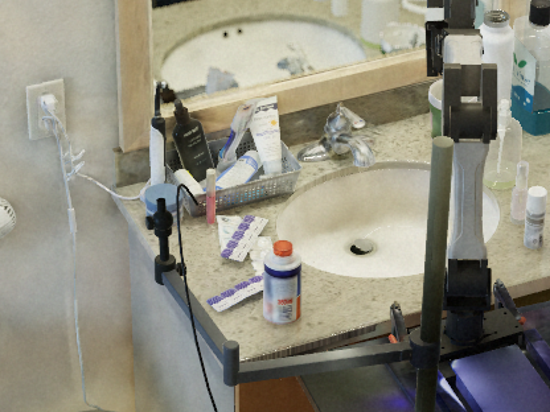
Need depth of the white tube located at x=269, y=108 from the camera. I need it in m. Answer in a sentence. From where the picture was taken, the white tube located at x=269, y=108 is about 4.50 metres away.
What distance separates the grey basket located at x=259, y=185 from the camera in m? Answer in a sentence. From the viewpoint of this photo, the grey basket located at x=259, y=185 is 4.42 metres away.
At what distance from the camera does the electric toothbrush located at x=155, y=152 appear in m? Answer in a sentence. The electric toothbrush located at x=155, y=152 lies at roughly 4.39 metres from the camera.
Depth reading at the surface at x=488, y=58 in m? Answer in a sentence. In this image, the depth of the surface at x=488, y=58 is roughly 4.53 metres.
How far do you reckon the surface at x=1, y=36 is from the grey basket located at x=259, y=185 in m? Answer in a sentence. The actual distance between the surface at x=1, y=36 and the grey basket located at x=259, y=185 is close to 0.56 metres.
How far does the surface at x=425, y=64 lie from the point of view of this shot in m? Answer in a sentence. The photo places the surface at x=425, y=64 at a depth of 4.62 metres.
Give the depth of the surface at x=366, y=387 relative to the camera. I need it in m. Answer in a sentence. The camera sees the surface at x=366, y=387 at a depth of 4.04 metres.
